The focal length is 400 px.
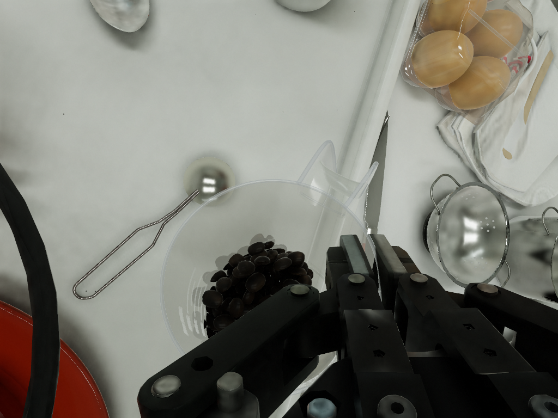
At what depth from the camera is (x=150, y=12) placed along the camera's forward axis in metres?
0.28

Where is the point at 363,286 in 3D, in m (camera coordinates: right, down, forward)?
(0.026, 0.024, 0.121)

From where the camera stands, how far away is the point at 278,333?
10.3 centimetres

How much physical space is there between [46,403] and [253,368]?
0.04 m

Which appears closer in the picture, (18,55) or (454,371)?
(454,371)

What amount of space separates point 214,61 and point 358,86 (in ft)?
0.43

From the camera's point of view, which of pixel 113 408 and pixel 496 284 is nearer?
pixel 113 408

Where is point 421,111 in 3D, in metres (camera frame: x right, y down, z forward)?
(0.140, -0.096, 0.391)

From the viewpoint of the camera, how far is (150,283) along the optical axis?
0.28 metres

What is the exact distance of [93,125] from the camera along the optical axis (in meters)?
0.27

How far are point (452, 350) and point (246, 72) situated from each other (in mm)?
270

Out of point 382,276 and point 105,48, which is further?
point 105,48

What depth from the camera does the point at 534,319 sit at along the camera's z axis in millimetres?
104

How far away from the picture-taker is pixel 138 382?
28.3 centimetres

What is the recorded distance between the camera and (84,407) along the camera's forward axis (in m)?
0.25

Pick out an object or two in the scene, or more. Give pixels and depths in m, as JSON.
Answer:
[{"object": "small steel colander", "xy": [479, 243], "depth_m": 0.403}, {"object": "small steel ladle", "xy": [212, 178], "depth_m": 0.299}]

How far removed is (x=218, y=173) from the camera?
297mm

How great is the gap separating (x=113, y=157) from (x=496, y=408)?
0.26 meters
